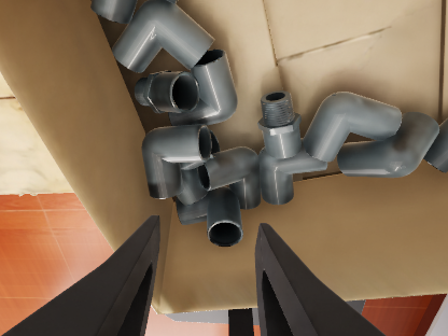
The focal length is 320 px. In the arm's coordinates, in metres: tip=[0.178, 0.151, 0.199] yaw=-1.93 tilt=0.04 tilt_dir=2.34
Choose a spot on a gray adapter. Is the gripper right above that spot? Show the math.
Gray adapter: pixel (287, 135)
Where the gripper would land: (215, 102)
Error right in the image ≈ 0.049 m
Error up in the image ≈ -0.020 m
Image right, in the arm's axes = (cos(yaw), sin(yaw)) = (cos(-1.93), sin(-1.93)) = (-0.352, -0.936)
Image up, in the arm's axes = (-sin(yaw), cos(yaw)) = (0.936, -0.352)
Move = error right * image right + error up * image up = 0.049 * (-0.352, -0.936) + (-0.020) * (0.936, -0.352) = (-0.036, -0.039) m
New position = tip + move = (0.178, 0.151) + (-0.036, -0.039) = (0.142, 0.112) m
Distance to move = sqrt((-0.036)^2 + (-0.039)^2) = 0.053 m
Lined up (within 0.02 m)? 0.053 >= 0.02, so no
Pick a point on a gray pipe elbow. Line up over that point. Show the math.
Gray pipe elbow: pixel (361, 117)
Where the gripper would land: (215, 102)
Error right in the image ≈ 0.094 m
Error up in the image ≈ -0.004 m
Image right, in the arm's axes = (cos(yaw), sin(yaw)) = (cos(-1.93), sin(-1.93)) = (-0.352, -0.936)
Image up, in the arm's axes = (-sin(yaw), cos(yaw)) = (0.936, -0.352)
Move = error right * image right + error up * image up = 0.094 * (-0.352, -0.936) + (-0.004) * (0.936, -0.352) = (-0.037, -0.087) m
New position = tip + move = (0.178, 0.151) + (-0.037, -0.087) = (0.141, 0.064) m
Distance to move = sqrt((-0.037)^2 + (-0.087)^2) = 0.095 m
Already lined up (within 0.02 m)? 0.095 >= 0.02, so no
